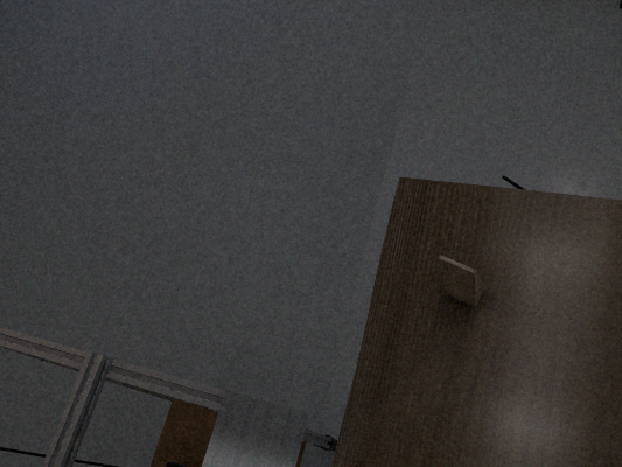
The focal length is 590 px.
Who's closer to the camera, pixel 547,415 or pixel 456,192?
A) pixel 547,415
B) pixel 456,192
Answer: A
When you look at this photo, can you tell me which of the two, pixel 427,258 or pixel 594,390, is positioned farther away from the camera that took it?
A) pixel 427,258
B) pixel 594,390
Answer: A
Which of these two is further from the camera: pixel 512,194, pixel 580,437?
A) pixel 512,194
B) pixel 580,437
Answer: A
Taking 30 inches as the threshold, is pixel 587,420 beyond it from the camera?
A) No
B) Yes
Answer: A
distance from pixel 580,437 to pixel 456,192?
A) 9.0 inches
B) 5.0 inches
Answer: A
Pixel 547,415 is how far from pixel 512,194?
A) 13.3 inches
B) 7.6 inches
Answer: B
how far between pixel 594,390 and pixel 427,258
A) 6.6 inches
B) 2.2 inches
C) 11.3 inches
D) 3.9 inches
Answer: A
